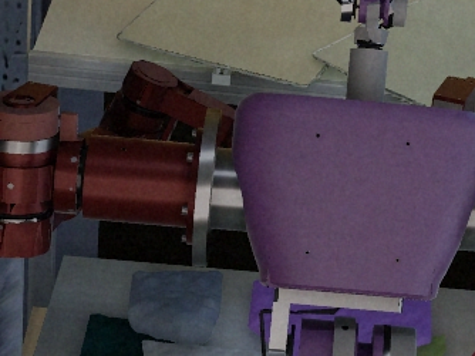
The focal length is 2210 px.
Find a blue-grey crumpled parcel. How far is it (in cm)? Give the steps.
Pixel: (188, 295)
Opposite edges: (127, 307), (220, 307)
Span in pixels = 220 - 127 = 93 px
Real span ≈ 14.8 cm
Distance = focal length · real span / span in pixels = 2210 · 14.8 / 93 = 351.7 cm
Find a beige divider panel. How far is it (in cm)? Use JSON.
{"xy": [215, 2], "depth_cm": 332.5}
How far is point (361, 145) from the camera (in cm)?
238.1
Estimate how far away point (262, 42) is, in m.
3.223
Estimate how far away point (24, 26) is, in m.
3.120
